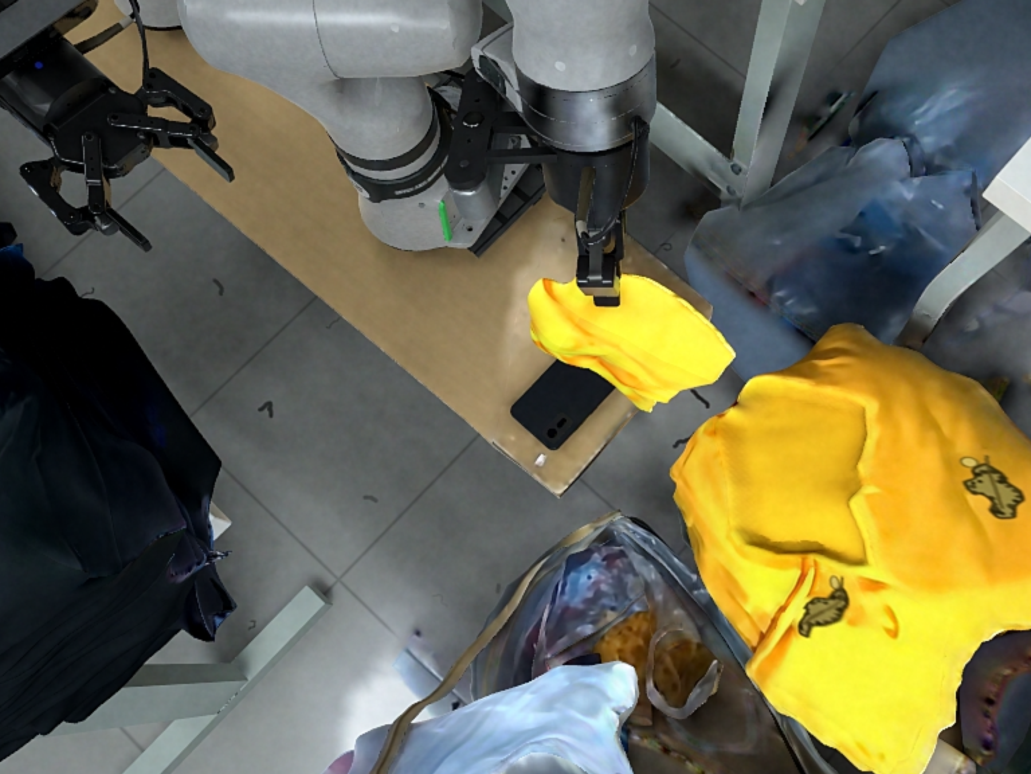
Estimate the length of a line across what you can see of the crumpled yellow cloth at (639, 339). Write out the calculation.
True span ~ 17.5 cm
Endpoints: (538, 280), (711, 382)
Apparent span = sqrt((711 - 538)**2 + (382 - 280)**2) = 201 px
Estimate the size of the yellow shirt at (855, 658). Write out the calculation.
True span ~ 19.8 cm
Endpoints: (784, 612), (938, 712)
Apparent span = sqrt((938 - 784)**2 + (712 - 612)**2) = 184 px
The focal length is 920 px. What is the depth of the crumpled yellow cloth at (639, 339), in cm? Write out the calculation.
Depth = focal length * true span / apparent span = 920 * 17.5 / 201 = 80.1 cm
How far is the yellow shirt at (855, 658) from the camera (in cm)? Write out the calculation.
Depth = focal length * true span / apparent span = 920 * 19.8 / 184 = 99.0 cm
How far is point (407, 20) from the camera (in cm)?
76.2
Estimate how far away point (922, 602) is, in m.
0.988
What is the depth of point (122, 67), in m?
1.215
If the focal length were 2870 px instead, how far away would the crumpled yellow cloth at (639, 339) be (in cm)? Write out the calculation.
Depth = focal length * true span / apparent span = 2870 * 17.5 / 201 = 249.9 cm
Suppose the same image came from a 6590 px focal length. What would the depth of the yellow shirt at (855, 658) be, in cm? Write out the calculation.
Depth = focal length * true span / apparent span = 6590 * 19.8 / 184 = 709.1 cm
